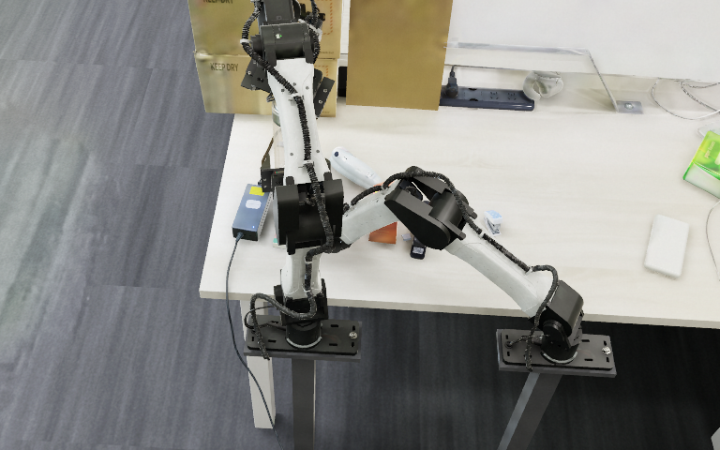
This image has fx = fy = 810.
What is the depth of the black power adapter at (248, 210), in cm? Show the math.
Real size ≈ 6.0 cm
Edge pixels: (238, 207), (266, 216)
Apparent size = √((266 − 238)² + (216 − 207)²) = 29 px
Depth = focal length × real size ÷ apparent size = 810 × 6.0 ÷ 29 = 167.6 cm
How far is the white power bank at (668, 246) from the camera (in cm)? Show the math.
Real size ≈ 7.3 cm
Edge pixels: (648, 242), (685, 250)
Apparent size = √((685 − 648)² + (250 − 242)²) = 38 px
Depth = focal length × real size ÷ apparent size = 810 × 7.3 ÷ 38 = 155.6 cm
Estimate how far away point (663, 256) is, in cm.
163.3
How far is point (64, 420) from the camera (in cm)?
214.0
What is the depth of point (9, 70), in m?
3.014
